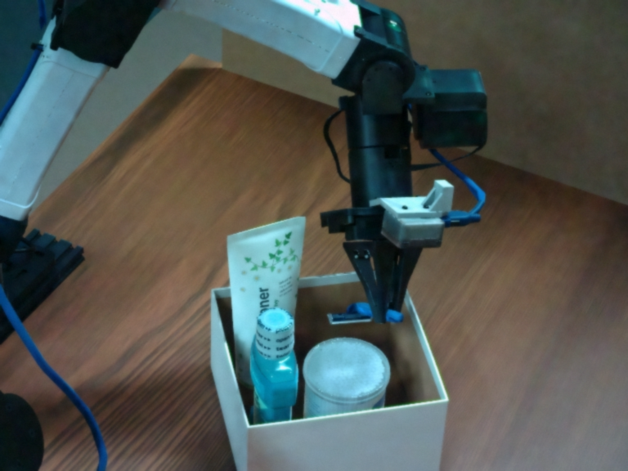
Q1. Camera distance of the blue razor at pixel <365, 311> (meters)? Format: JSON
A1. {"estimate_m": 1.67}

Q2. Quick one: depth of the point at <227, 24> (meters)? Format: JSON
A2. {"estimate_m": 1.53}

Q3. Which is nearer in depth, the point at <204, 103> or the point at <377, 139>? Format: JSON
A3. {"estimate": "point at <377, 139>"}

Q4. depth from camera for the point at <47, 235>
[meters] Format: JSON
A4. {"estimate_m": 1.87}

Q5. Quick check: how far is the blue razor at pixel <365, 311> from the point at <227, 24> (meters)? Format: JSON
A5. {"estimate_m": 0.31}

Q6. What distance is there between the point at <377, 139> and the point at <204, 103> (meters)? Format: JSON
A6. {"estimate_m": 0.51}

